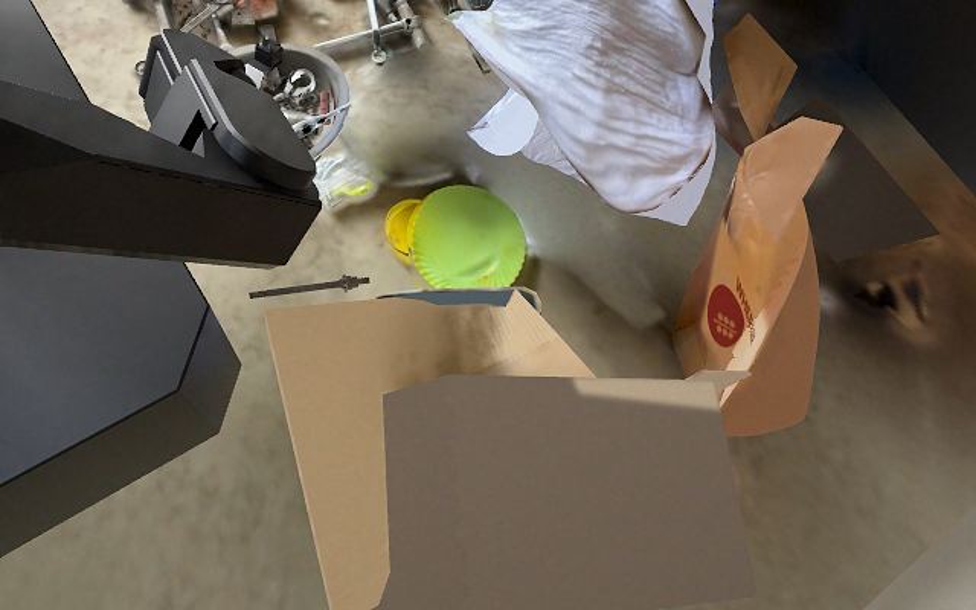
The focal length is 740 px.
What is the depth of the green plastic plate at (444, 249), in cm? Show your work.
True span ≈ 16.9 cm
Opposite edges: (407, 236), (524, 236)
Span in pixels = 524 - 407 = 117 px
Depth = focal length × true span / span in pixels = 740 × 16.9 / 117 = 106.9 cm
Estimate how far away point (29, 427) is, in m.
0.656
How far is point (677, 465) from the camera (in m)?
0.749
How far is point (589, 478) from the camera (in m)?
0.703
